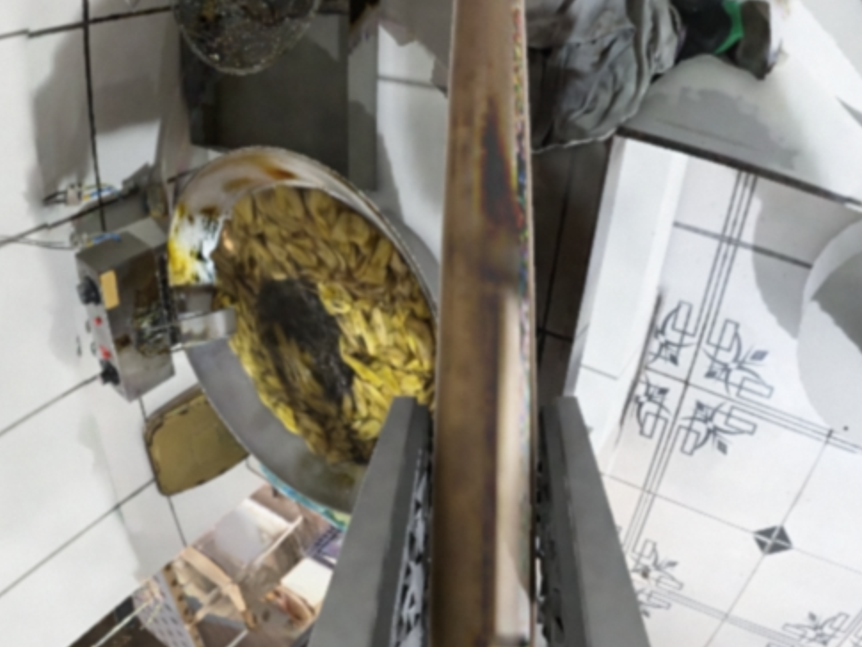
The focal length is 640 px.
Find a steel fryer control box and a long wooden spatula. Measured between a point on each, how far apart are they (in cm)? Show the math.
Steel fryer control box: at (107, 269), depth ≈ 83.4 cm
Long wooden spatula: at (484, 365), depth ≈ 9.9 cm
Gap in the image plane ≈ 59.2 cm
Depth gap = 83.4 − 9.9 = 73.5 cm
Distance = √(gap in the image plane² + depth gap²) = √(59.2² + 73.5²) = 94.4 cm
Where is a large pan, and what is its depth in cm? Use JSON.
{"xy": [210, 205], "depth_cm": 89.1}
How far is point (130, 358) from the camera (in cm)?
92.7
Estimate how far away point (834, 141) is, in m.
0.626
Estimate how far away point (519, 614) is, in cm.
8.7
